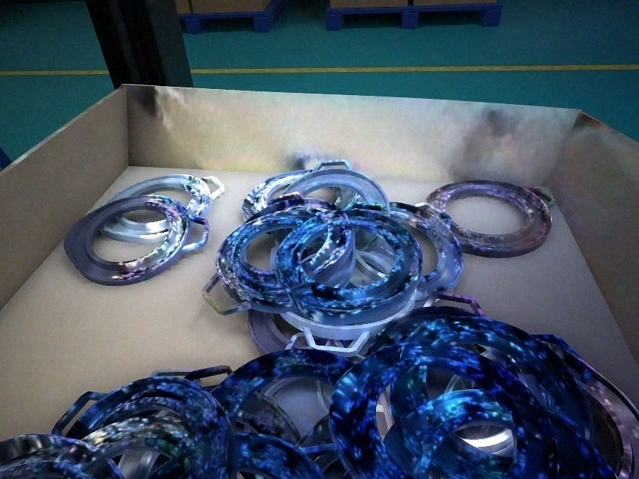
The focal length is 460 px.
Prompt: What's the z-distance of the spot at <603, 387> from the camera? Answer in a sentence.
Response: The depth is 180 mm.

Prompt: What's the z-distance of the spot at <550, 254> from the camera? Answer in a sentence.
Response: That's 255 mm.

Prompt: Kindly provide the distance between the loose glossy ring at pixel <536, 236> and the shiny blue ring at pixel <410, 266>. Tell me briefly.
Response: About 90 mm apart.

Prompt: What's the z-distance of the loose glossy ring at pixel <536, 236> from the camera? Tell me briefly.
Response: Roughly 260 mm from the viewpoint.

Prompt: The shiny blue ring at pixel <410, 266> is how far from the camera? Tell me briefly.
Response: Approximately 216 mm.

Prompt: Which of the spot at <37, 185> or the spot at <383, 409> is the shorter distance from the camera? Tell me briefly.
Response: Going with the spot at <383, 409>.

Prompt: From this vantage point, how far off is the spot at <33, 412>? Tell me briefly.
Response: 190 mm, roughly.

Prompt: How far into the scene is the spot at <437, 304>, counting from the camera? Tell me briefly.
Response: About 230 mm.

